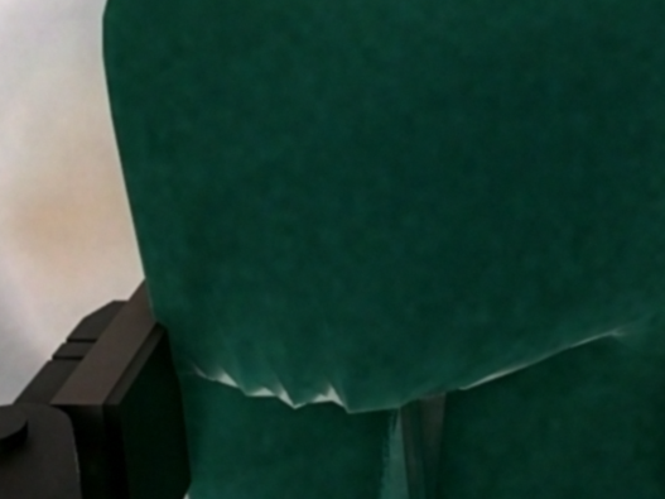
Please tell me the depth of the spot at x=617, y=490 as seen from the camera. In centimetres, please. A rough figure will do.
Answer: 11 cm
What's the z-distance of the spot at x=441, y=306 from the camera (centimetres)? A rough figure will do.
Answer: 10 cm
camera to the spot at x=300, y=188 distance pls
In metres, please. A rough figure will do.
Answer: 0.10 m
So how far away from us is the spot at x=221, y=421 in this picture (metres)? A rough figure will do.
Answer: 0.12 m
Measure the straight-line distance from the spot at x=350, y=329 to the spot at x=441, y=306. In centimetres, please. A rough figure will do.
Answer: 1 cm
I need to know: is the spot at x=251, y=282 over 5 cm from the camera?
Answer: Yes
